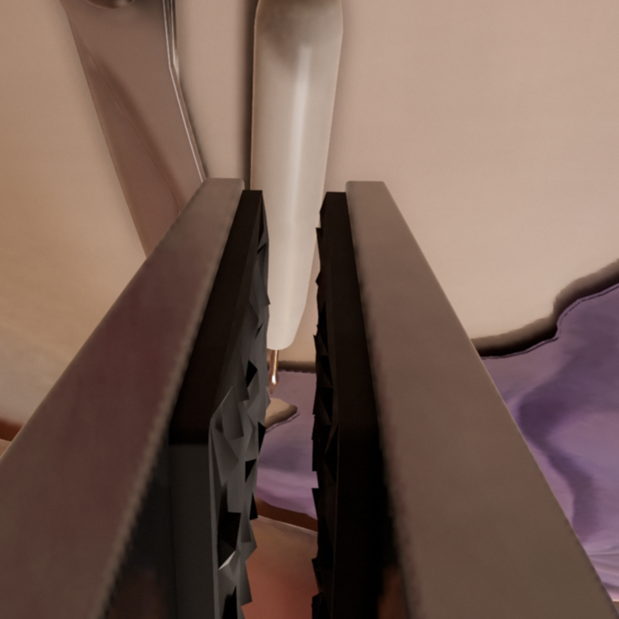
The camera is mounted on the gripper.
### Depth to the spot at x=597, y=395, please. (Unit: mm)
152 millimeters.

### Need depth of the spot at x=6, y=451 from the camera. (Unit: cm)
It's about 3.4 centimeters away.

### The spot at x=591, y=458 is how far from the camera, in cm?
I'd say 16.6 centimeters.

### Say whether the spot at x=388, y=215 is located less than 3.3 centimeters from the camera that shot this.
no

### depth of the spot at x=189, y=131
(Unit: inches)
I'd estimate 4.1 inches.

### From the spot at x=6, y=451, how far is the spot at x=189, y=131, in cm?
About 7.7 centimeters.

